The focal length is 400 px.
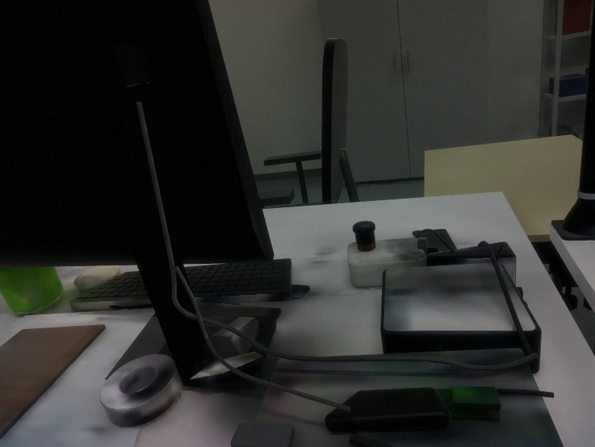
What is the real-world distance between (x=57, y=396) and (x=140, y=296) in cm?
20.2

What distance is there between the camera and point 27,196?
52.4cm

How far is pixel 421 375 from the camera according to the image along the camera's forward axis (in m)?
0.344

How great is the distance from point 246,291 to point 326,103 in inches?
29.17

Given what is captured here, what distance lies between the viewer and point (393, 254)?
570 millimetres

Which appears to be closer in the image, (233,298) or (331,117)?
(233,298)

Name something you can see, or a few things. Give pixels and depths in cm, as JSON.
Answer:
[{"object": "stop button", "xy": [381, 253], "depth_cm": 58.1}, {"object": "notebook", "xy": [30, 358], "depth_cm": 54.9}]

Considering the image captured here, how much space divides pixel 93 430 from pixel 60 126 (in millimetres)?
337

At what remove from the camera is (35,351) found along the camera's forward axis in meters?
0.565

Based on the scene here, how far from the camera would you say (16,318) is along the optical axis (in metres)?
0.695

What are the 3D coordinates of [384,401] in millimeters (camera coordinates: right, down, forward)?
(68, 138, 308)

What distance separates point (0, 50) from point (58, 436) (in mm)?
422

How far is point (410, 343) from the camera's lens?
40.3 cm

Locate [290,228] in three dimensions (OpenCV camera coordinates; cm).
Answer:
(-1.6, 1.1, 86.7)

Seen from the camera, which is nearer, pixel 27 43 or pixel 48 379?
pixel 27 43

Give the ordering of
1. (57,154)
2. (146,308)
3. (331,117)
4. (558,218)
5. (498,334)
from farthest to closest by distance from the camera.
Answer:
(331,117) > (558,218) > (146,308) > (57,154) > (498,334)

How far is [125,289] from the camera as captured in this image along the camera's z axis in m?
0.687

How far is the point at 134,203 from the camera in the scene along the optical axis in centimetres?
35.7
